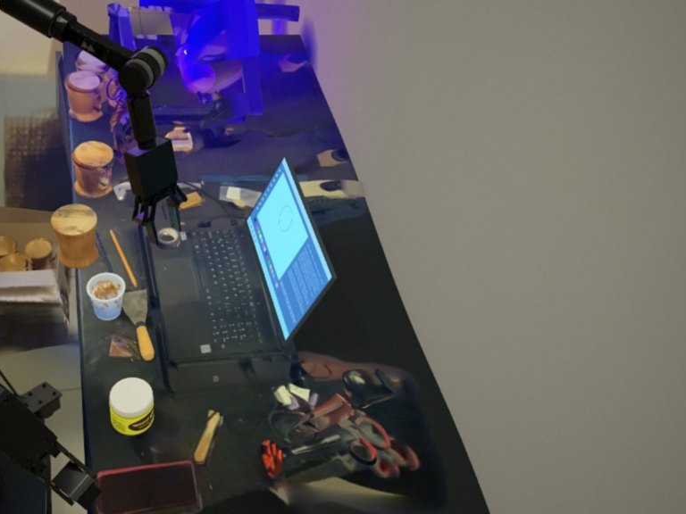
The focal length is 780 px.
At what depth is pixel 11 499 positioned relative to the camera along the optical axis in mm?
1735

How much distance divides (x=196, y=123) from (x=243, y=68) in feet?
0.718

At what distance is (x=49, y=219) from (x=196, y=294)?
2.987 ft

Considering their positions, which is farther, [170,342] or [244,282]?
[244,282]

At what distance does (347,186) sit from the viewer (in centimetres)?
192.4

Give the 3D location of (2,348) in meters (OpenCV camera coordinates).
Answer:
(-1.024, 0.275, 2.277)

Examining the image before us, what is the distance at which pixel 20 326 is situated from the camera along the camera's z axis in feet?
7.369

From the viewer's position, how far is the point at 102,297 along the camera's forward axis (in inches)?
59.46

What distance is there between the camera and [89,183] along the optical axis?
173.9 cm

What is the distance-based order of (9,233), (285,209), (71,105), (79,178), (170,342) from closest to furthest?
(170,342) < (285,209) < (79,178) < (71,105) < (9,233)

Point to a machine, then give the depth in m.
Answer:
[179, 115], 1.804 m

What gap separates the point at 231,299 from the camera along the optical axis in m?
1.614

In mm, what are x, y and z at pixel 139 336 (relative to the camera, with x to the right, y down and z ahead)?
(-402, 158, 1514)

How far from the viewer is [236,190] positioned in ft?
6.090

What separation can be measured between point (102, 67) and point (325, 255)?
2.946 feet

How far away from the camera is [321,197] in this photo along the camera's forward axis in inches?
74.13

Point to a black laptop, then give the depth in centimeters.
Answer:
(280,247), 160.8 centimeters

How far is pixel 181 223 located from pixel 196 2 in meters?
0.749

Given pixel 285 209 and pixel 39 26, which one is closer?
pixel 39 26
